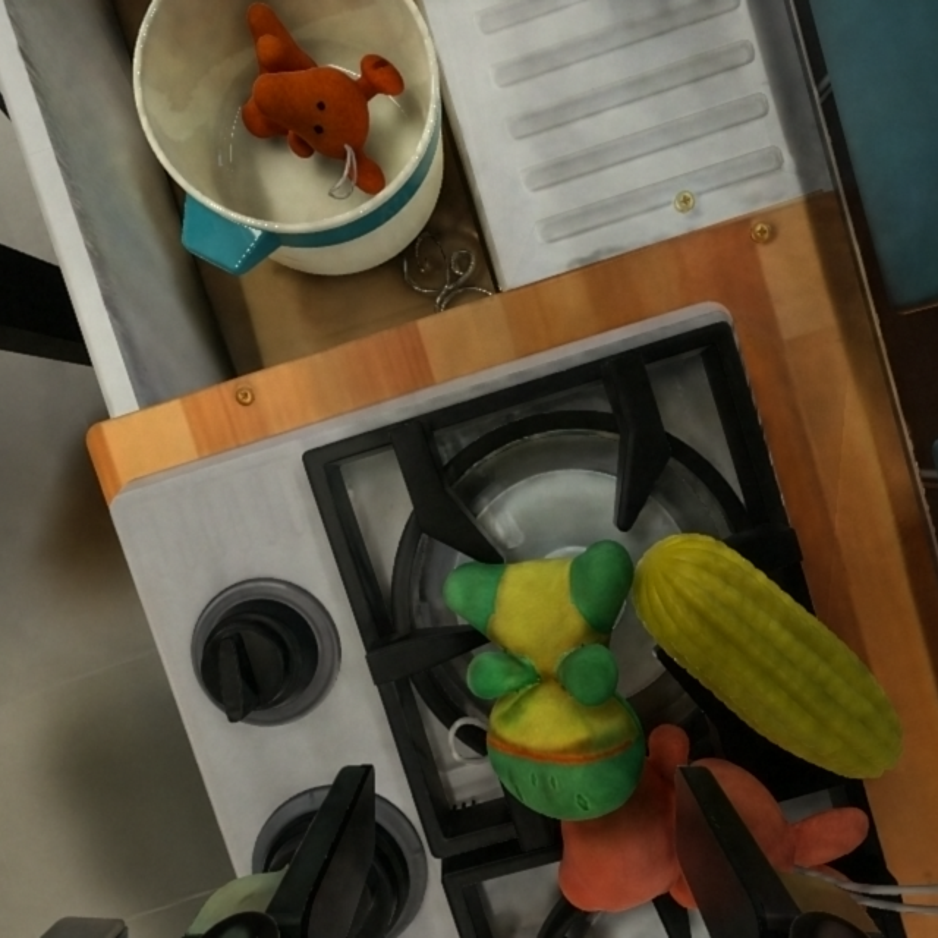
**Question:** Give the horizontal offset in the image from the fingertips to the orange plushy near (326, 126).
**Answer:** left: 0.087 m

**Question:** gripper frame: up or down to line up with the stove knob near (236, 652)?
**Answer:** up

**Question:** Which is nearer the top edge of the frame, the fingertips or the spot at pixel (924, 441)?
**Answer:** the spot at pixel (924, 441)

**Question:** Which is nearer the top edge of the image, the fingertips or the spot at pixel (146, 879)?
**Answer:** the fingertips

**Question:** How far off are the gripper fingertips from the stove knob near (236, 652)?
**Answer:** 0.091 m

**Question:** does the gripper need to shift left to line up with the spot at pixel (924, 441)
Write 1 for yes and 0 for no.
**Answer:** 0

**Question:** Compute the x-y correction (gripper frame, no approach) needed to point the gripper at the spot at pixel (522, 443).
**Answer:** right: 0.001 m / up: 0.082 m

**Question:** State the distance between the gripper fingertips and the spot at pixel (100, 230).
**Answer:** 0.253 m

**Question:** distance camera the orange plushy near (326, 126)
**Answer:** 0.225 m

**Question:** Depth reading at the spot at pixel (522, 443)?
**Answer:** 0.160 m

